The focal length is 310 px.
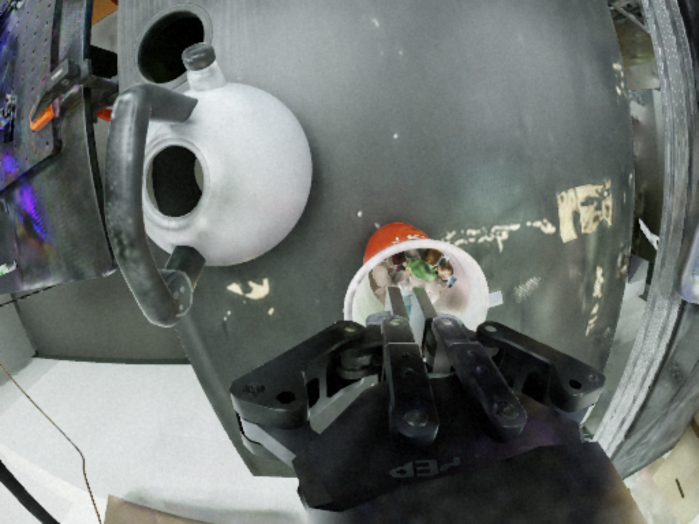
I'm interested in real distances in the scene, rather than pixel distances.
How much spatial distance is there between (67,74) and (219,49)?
0.463 feet

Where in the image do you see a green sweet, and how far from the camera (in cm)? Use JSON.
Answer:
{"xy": [425, 269], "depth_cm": 18.1}

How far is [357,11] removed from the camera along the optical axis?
19.0cm

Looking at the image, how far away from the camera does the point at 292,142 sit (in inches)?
7.14

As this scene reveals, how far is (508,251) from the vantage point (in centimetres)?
25.0

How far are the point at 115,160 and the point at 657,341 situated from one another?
0.493 metres

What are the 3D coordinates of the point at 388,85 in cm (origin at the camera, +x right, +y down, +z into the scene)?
(3.0, -13.5, 21.0)

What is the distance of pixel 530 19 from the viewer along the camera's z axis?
182 mm

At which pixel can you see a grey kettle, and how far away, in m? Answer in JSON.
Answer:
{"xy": [163, 152], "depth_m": 0.208}

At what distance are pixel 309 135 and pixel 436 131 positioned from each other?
9.8 centimetres

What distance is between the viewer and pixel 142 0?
17.6 cm

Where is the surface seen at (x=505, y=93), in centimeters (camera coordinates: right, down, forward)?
(12.8, -13.8, 20.7)

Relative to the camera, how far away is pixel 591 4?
0.543 ft

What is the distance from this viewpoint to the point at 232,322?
0.276 meters

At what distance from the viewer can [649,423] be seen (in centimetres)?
24.5

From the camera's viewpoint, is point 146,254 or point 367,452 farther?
point 146,254

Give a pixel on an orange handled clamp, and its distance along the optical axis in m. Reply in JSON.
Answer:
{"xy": [58, 85], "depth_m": 0.155}

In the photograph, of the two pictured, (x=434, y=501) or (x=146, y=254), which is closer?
(x=434, y=501)

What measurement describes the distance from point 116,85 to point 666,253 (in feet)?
2.019

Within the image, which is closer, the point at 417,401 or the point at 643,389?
the point at 417,401
